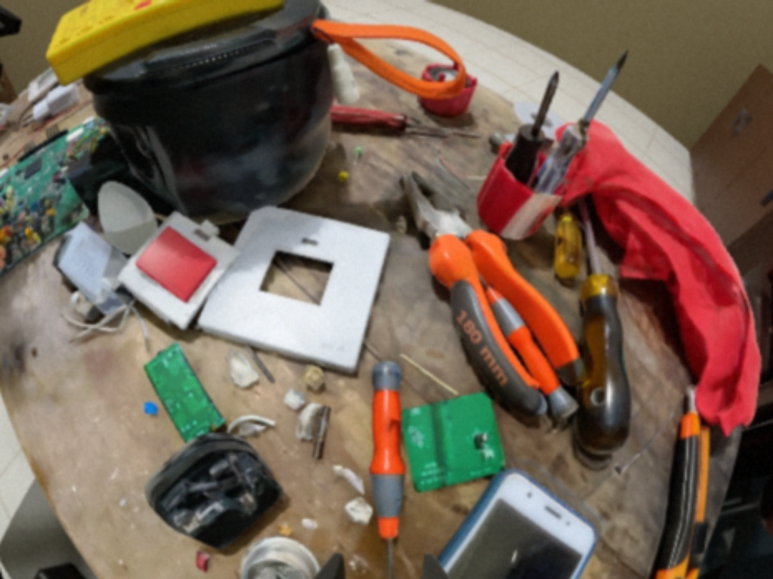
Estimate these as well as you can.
So if I just push forward from here, do I pass within 2 in of the white switch cover plate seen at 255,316? Reply YES or NO.
NO
How big is the gap between the gripper tips and the switch seen at 165,283? Use a full sentence.
Measured from the fingertips, the switch seen at 165,283 is 6.7 in away.
From where this photo was taken, how far away is the white switch cover plate? Use a full sentence.
In camera coordinates, the white switch cover plate has a depth of 7.2 in.
Report the depth value at the orange handled screwdriver seen at 386,386. Use a full sentence.
From where the picture was taken, the orange handled screwdriver seen at 386,386 is about 6.8 in away.
Project the fingertip-to-red cloth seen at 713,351 vector onto the approach axis: how long is it? Use a full sentence.
In the gripper's forward direction, the gap from the tips to the red cloth measures 3.8 in.
Report the distance the clear handled screwdriver seen at 574,135 lies ahead of the fingertips along the gripper's heading. Use a full sentence.
The clear handled screwdriver seen at 574,135 lies ahead of the gripper tips, along the gripper axis, by 3.7 in.
Need the left-right offset of the clear handled screwdriver seen at 574,135 wrt the fingertips. Use a full sentence.
To be in line with the clear handled screwdriver seen at 574,135, the fingertips should slide 4.2 in to the right.
